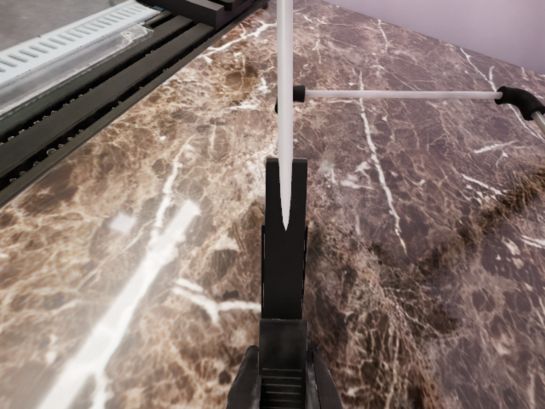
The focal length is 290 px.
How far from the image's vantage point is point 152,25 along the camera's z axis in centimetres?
36.2

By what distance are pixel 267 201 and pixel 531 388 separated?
19.3cm

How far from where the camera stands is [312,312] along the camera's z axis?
0.164m

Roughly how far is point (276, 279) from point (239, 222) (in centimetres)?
10.4

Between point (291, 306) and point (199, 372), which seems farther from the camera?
point (199, 372)

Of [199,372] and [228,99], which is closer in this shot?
[199,372]

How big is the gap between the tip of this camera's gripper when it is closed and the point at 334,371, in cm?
7.0

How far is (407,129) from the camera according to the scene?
314 millimetres

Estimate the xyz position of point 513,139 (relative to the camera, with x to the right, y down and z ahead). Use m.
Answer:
(0.291, -0.079, 0.351)

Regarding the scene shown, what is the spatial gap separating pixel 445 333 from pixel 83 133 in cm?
27.9

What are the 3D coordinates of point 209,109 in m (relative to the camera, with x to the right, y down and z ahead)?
(-0.058, -0.087, 0.266)

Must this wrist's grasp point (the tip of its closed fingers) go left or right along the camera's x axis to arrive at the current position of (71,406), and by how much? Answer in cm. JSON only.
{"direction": "left", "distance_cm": 8.5}

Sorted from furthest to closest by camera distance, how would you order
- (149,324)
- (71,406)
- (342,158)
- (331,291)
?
(342,158), (331,291), (149,324), (71,406)

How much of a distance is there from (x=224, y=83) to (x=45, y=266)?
226 millimetres

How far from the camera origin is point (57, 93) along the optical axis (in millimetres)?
238

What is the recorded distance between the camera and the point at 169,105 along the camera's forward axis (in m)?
0.259

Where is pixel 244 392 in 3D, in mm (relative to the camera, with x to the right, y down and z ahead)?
(-7, 45, 70)

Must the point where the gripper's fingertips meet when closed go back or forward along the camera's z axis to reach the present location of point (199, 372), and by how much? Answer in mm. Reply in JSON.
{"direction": "forward", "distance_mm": 41}

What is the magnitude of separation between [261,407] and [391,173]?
0.749ft

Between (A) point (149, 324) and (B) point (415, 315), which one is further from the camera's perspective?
(B) point (415, 315)

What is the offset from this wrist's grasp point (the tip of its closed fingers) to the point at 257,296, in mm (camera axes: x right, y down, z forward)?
(-11, 3, 70)

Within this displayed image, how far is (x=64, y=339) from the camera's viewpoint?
13.3 cm

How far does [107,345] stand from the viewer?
13.5cm

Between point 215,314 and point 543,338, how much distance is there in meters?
0.205

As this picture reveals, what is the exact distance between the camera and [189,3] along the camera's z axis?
1.217 feet

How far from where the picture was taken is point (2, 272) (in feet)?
0.477

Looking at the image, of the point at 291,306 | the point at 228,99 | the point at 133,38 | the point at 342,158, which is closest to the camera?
the point at 291,306
